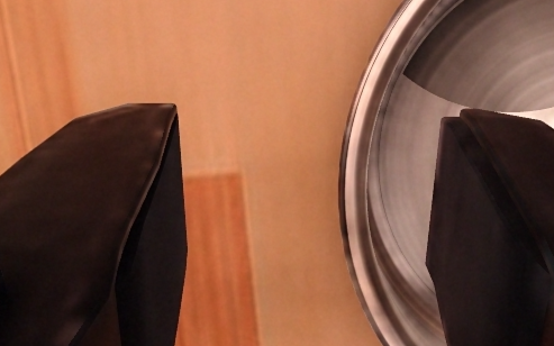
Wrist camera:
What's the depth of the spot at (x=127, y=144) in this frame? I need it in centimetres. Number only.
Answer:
7.0
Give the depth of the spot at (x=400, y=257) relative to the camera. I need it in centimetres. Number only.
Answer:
13.7
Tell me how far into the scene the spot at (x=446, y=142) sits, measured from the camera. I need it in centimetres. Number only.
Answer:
7.9
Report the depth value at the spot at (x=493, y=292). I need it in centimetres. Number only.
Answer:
5.9
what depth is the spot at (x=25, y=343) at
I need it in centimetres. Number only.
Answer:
4.3
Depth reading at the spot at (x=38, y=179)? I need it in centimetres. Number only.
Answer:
6.3
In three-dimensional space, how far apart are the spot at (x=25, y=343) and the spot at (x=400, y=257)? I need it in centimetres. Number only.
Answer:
10.3
